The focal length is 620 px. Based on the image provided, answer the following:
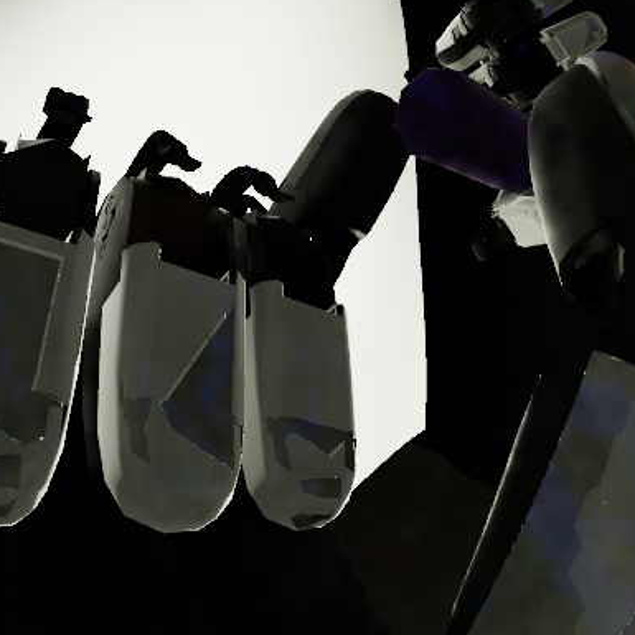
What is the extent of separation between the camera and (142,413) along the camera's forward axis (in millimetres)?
59

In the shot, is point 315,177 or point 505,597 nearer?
point 505,597

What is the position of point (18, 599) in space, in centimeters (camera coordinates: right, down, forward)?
(-3.8, 3.5, 6.6)

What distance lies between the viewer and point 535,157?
86 millimetres

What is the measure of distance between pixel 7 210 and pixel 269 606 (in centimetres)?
6.9

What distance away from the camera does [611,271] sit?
0.076 m

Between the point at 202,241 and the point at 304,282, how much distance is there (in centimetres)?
2.0

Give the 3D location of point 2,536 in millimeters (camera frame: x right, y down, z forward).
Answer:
(-43, 30, 73)

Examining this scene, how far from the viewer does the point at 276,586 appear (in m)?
0.093

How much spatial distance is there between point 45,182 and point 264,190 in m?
0.037

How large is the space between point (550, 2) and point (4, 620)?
223mm

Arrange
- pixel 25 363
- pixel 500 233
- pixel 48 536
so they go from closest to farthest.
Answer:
pixel 25 363, pixel 48 536, pixel 500 233

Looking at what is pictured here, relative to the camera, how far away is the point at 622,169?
0.235 feet

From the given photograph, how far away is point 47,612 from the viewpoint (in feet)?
0.218

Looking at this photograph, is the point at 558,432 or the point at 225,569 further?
the point at 225,569

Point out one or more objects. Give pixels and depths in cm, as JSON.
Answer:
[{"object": "purple-handled rod", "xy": [467, 144], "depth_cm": 10.4}]

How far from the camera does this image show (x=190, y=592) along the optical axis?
0.084m

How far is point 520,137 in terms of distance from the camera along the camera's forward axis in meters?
0.115
